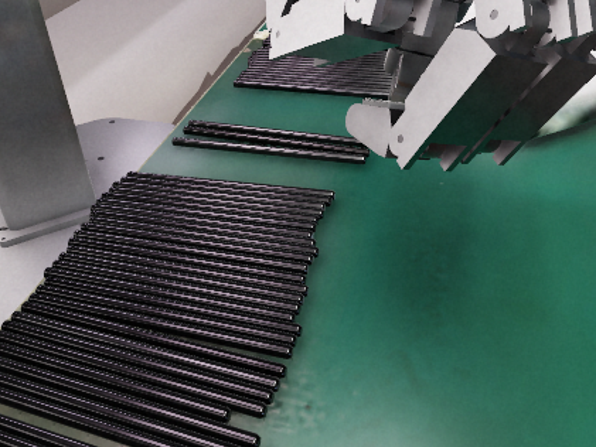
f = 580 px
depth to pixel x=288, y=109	56.6 centimetres
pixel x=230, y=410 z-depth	29.6 centimetres
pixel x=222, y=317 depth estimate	34.5 centimetres
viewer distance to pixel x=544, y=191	44.5 centimetres
